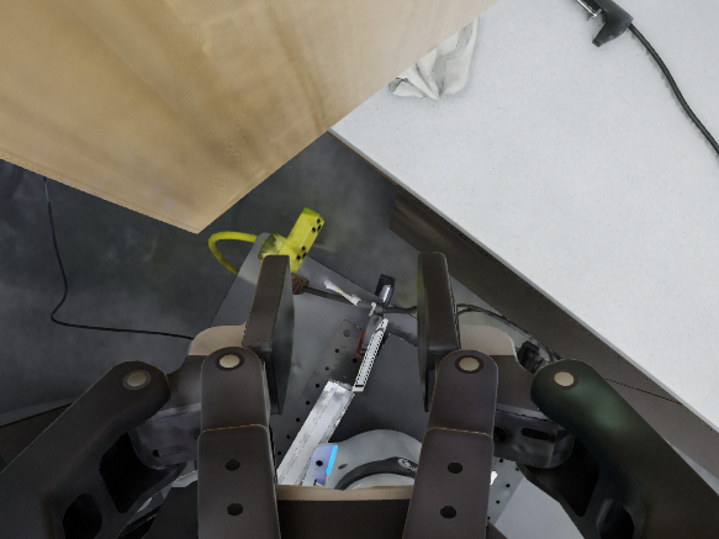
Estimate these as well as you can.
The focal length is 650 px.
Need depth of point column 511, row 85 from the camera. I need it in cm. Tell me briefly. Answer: The camera depth at point column 511, row 85 is 75.7 cm.
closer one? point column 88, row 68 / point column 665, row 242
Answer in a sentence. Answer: From the camera's viewpoint, the closer of point column 88, row 68 and point column 665, row 242 is point column 88, row 68.
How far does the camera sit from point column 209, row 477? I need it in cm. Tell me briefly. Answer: The camera depth at point column 209, row 477 is 9.7 cm.
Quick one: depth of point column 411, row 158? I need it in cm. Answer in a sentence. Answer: Measured from the camera, point column 411, row 158 is 75.5 cm away.
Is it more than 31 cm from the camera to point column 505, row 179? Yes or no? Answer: yes
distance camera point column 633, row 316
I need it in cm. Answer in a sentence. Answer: Seen from the camera, point column 633, row 316 lies at a depth of 74.2 cm.
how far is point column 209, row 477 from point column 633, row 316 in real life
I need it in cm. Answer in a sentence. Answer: As the crow flies, point column 633, row 316 to point column 209, row 477 is 73.8 cm.
